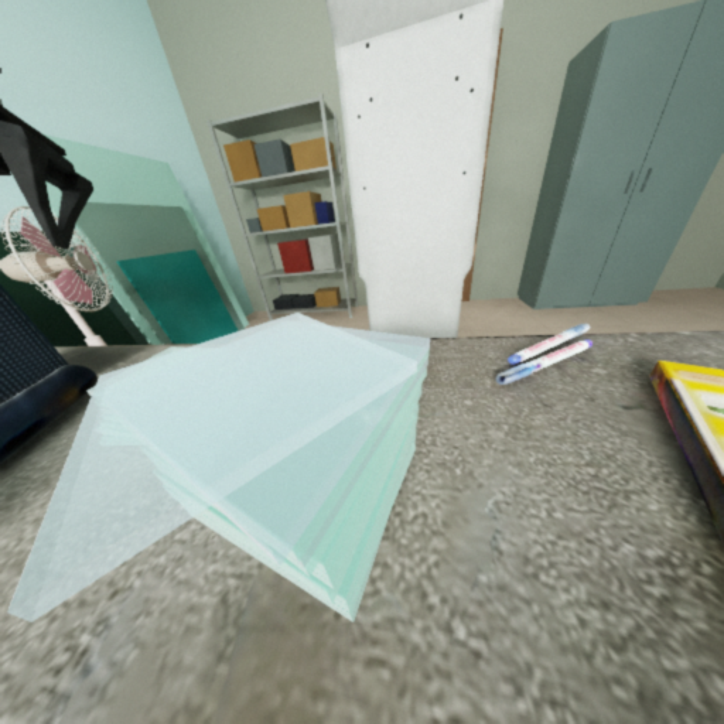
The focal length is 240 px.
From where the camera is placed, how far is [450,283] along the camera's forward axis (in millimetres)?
388

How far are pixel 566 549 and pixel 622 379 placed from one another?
7.31 inches

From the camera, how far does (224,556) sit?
0.421ft

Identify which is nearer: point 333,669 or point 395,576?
point 333,669

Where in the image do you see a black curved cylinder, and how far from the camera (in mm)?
(34, 416), 224 mm

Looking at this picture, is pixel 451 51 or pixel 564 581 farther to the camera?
pixel 451 51

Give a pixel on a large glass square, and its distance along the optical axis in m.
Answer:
(180,464), 0.055 m

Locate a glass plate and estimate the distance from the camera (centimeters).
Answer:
(369,492), 7.9 centimeters

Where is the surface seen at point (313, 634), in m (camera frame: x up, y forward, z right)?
(-0.115, 0.100, -0.021)

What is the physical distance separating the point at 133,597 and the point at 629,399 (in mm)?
351

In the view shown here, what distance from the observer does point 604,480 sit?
0.142 metres

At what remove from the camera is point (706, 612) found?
0.308 ft

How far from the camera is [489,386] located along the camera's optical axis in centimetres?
22.7

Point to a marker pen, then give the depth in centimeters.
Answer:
(529, 352), 25.4 centimeters

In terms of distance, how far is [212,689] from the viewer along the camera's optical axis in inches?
3.56

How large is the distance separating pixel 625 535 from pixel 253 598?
0.603ft

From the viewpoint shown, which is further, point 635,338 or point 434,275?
point 434,275

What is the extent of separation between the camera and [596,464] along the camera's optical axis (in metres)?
0.150

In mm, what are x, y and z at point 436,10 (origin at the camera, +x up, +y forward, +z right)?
(372, 252, 79)

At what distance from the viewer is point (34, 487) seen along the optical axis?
181 mm
